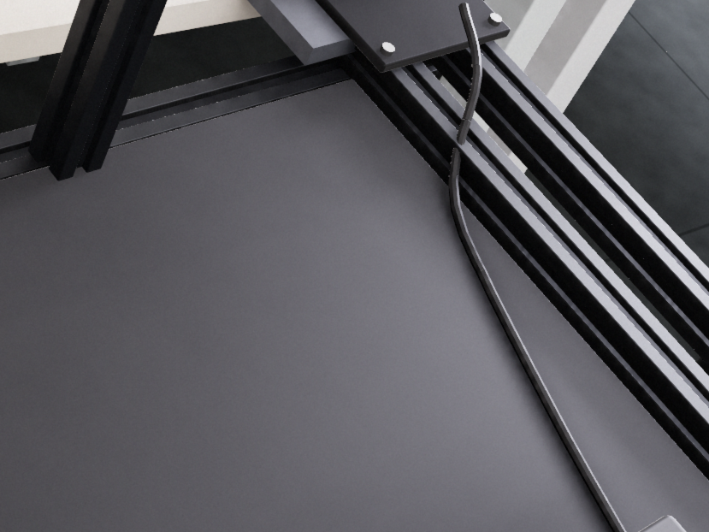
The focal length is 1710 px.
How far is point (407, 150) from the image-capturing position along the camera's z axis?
1.082 m

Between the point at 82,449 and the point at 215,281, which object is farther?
the point at 215,281

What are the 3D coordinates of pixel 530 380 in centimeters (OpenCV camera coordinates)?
(10.1, 6.6, 98.3)

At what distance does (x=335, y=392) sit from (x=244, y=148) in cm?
18.1

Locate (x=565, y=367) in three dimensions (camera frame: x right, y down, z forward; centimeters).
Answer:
(12.4, 6.0, 100.5)

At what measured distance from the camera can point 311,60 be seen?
108.2 cm

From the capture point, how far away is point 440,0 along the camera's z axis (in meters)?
1.147

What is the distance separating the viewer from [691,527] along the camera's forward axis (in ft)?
3.143

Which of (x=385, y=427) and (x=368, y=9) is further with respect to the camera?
(x=368, y=9)

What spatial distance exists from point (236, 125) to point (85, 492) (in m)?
0.296

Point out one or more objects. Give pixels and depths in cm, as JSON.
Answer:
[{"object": "dark grey cable", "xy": [608, 510], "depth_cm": 93.4}]

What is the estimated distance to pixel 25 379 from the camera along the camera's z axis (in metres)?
0.851

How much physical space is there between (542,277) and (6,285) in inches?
13.19

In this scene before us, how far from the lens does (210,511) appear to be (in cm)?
84.1

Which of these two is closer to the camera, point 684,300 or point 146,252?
point 146,252

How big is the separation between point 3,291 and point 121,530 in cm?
15.0

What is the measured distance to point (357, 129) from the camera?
1077 mm

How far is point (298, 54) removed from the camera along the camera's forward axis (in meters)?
1.083
